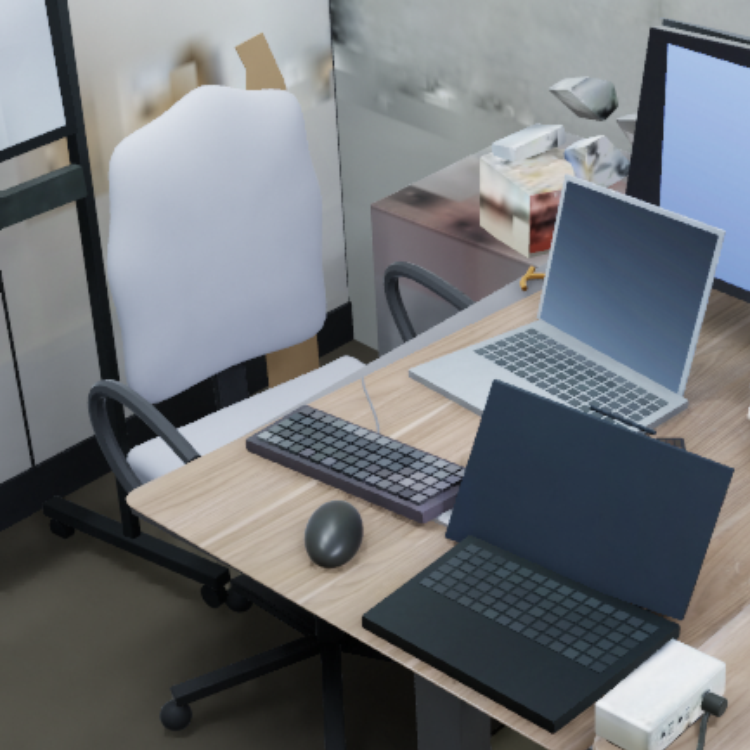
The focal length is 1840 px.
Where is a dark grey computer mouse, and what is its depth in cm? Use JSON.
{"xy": [331, 536], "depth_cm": 224.4}
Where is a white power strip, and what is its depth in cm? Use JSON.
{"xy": [662, 711], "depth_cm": 189.6}
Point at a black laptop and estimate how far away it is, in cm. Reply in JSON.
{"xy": [527, 626], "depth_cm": 211.9}
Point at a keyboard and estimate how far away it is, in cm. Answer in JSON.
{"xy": [295, 435], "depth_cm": 245.1}
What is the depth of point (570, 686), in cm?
202.9
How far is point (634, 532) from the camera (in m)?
2.156
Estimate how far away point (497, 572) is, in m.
2.205
